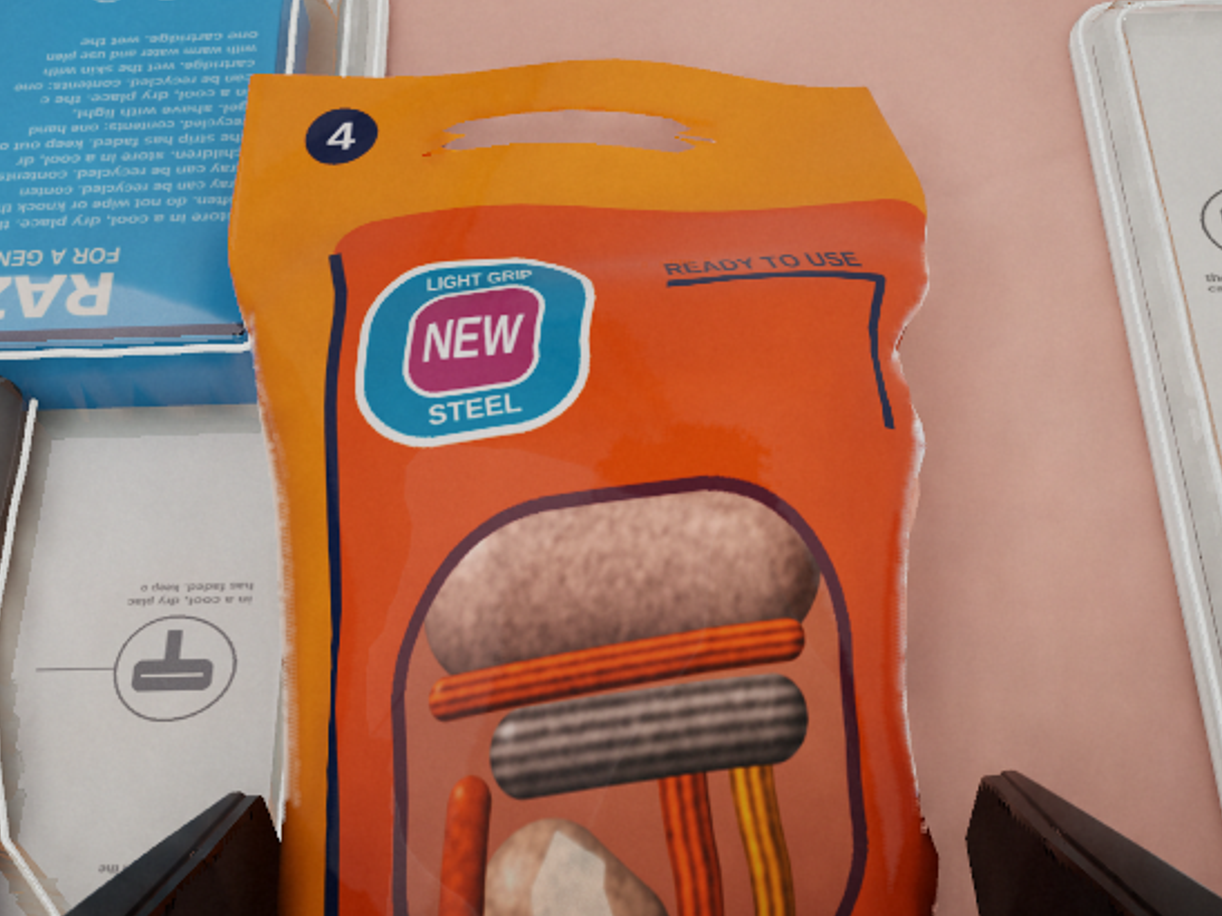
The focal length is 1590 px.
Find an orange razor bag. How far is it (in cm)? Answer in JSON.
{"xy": [499, 374], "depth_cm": 15.2}
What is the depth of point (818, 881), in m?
0.127
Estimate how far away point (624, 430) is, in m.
0.145
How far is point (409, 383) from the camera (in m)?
0.152
